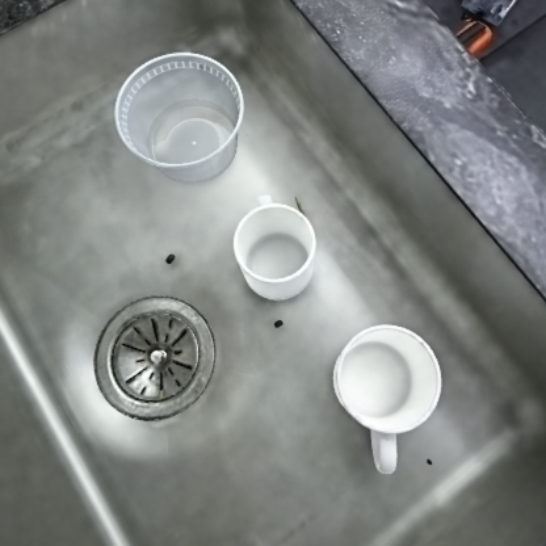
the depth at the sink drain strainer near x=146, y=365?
52.8 centimetres
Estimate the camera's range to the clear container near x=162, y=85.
51.2 centimetres
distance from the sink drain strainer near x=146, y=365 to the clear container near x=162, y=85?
27.6 centimetres
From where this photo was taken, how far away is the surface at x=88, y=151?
54.7 centimetres
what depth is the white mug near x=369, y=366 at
48.6 centimetres
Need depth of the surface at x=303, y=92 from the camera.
51.0 centimetres
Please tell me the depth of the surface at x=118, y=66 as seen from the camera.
52.2 centimetres
